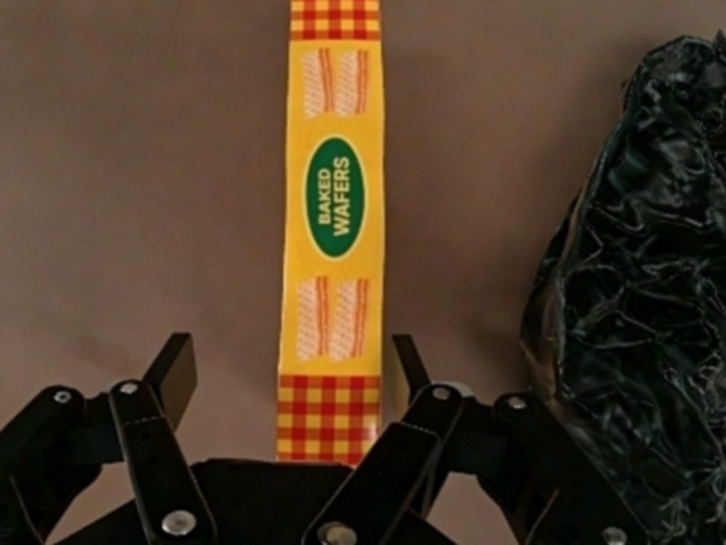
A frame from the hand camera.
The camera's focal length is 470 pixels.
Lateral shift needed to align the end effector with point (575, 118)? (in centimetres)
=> right by 16
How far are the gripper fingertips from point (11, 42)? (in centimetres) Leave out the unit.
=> 29
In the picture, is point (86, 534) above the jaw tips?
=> no
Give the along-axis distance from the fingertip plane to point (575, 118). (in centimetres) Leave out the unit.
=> 11
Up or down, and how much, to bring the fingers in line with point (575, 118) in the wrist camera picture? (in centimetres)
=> up by 9
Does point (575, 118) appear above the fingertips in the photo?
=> yes
